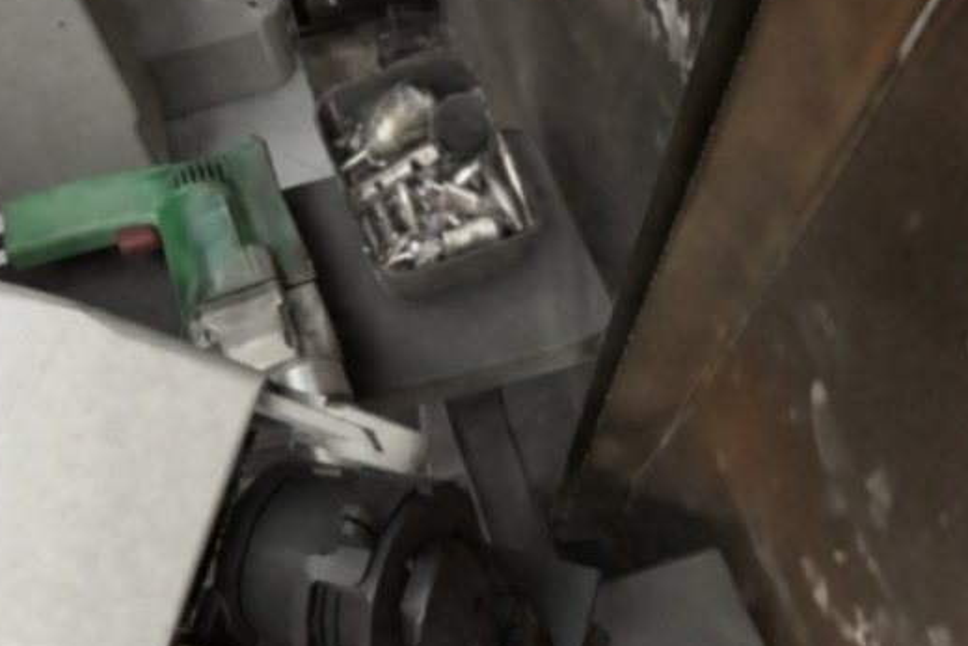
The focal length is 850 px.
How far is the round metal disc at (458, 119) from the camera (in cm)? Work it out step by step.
True size ≈ 4.1 cm
Endpoints: (441, 102), (483, 145)
Apparent size = sqrt((483 - 441)^2 + (145 - 102)^2) = 60 px
Depth = focal length * true size / apparent size = 850 * 4.1 / 60 = 58.1 cm
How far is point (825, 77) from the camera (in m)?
0.300
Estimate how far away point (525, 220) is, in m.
0.547
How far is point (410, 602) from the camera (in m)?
0.230
